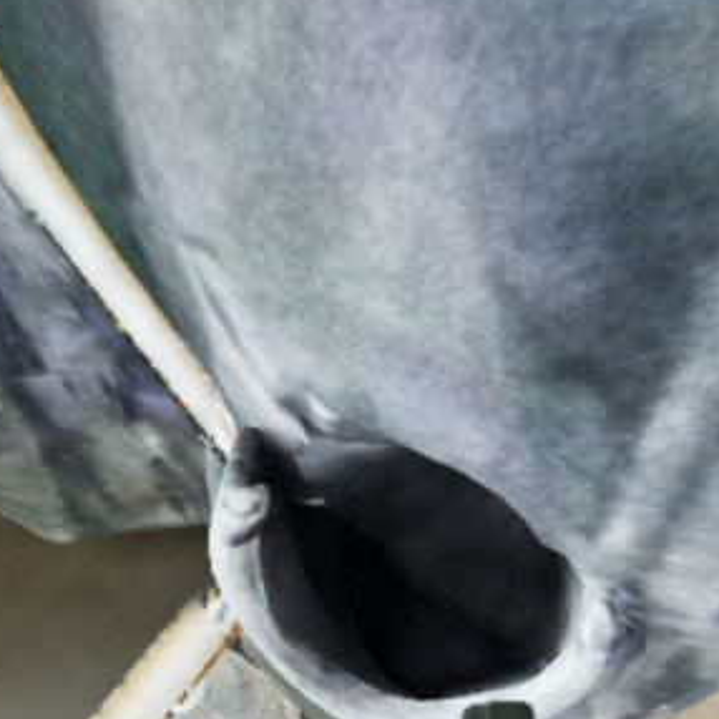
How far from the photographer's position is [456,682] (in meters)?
0.268

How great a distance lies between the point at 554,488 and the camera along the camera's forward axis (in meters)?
0.128

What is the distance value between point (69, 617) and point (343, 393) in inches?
26.90

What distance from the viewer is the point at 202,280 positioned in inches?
5.73

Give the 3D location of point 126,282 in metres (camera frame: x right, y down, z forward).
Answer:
(-0.043, -0.013, 0.181)

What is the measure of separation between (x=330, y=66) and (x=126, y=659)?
712 millimetres

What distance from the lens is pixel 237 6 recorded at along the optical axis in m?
0.090

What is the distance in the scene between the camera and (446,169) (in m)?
0.089

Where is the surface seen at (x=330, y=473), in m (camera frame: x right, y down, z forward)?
(-0.006, 0.029, 0.220)

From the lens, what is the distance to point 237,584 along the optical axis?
15.5 centimetres

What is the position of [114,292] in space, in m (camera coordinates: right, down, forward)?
(-0.046, -0.011, 0.184)

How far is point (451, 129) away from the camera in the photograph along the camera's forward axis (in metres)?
0.085

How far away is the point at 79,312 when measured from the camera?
1.395ft

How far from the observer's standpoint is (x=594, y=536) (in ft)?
0.442

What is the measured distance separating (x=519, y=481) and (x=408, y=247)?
0.153 feet
